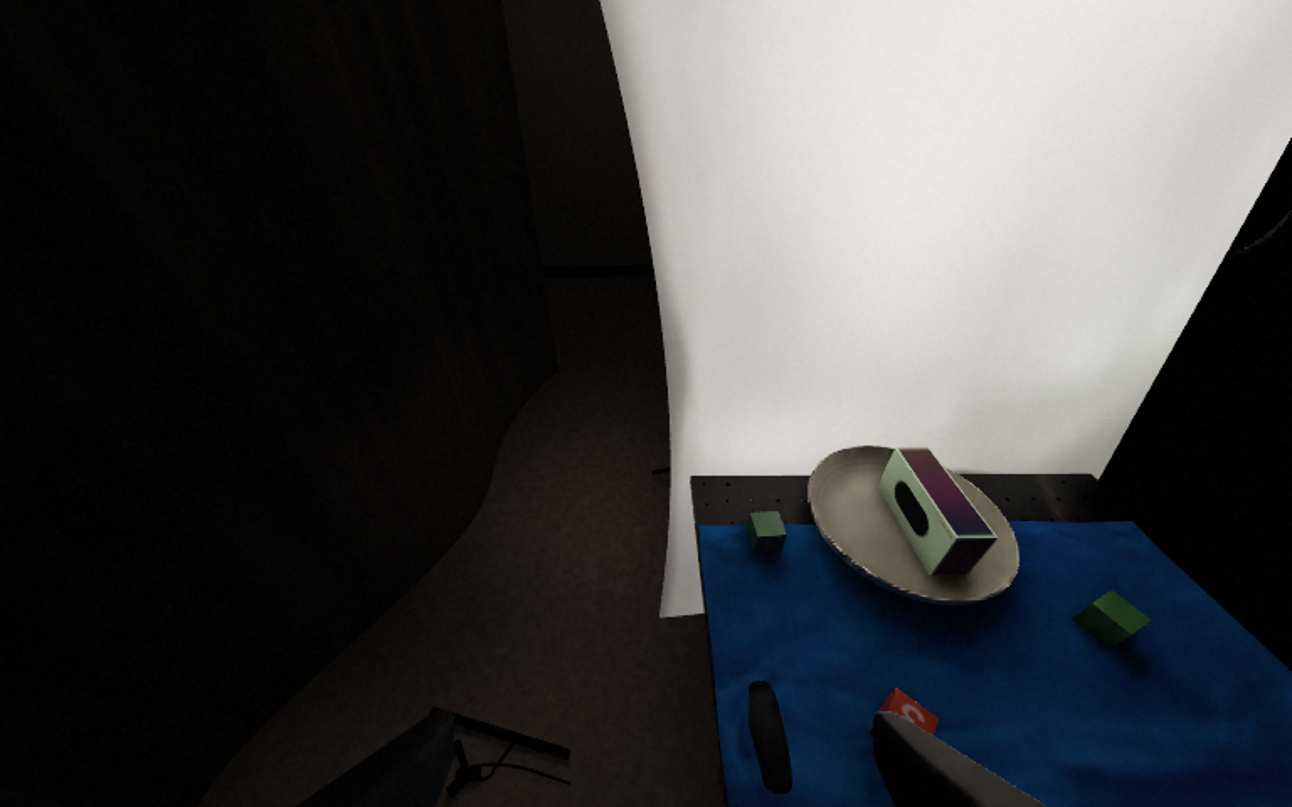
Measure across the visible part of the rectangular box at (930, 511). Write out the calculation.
Actual span ~ 7.2 cm
Edges: (903, 532), (960, 489)
Span in pixels = sqrt((960 - 903)**2 + (532 - 489)**2) = 71 px
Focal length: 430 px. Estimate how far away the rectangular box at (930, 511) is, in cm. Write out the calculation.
Depth = focal length * actual span / span in pixels = 430 * 7.2 / 71 = 43.6 cm
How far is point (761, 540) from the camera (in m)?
0.431
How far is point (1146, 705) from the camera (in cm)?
34.0
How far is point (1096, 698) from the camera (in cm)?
34.4
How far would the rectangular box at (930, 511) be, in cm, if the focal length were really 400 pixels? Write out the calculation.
Depth = focal length * actual span / span in pixels = 400 * 7.2 / 71 = 40.6 cm
